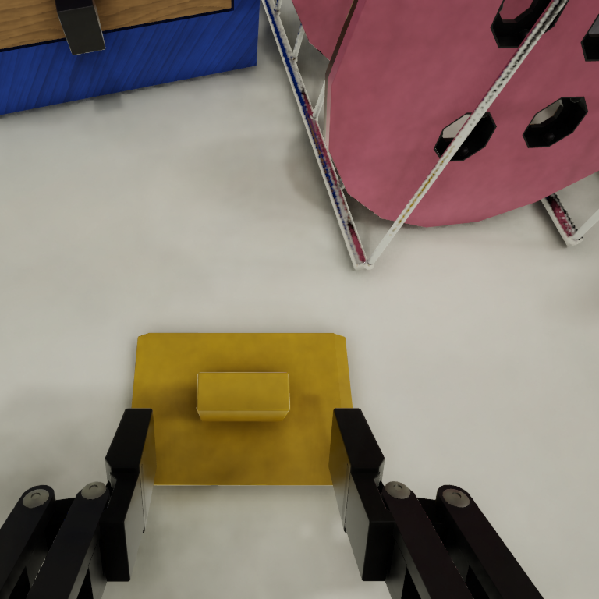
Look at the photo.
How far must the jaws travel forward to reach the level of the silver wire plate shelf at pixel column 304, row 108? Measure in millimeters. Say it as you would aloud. one hundred twenty-one millimetres
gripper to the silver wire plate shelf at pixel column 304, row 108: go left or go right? right
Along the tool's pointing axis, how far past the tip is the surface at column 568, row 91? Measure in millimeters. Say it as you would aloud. fifty-six millimetres
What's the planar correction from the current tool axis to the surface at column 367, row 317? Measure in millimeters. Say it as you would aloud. right: forty-six millimetres and up: nine millimetres
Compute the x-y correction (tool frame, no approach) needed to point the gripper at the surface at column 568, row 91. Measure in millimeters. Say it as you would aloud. right: ninety-six millimetres and up: eighty-two millimetres
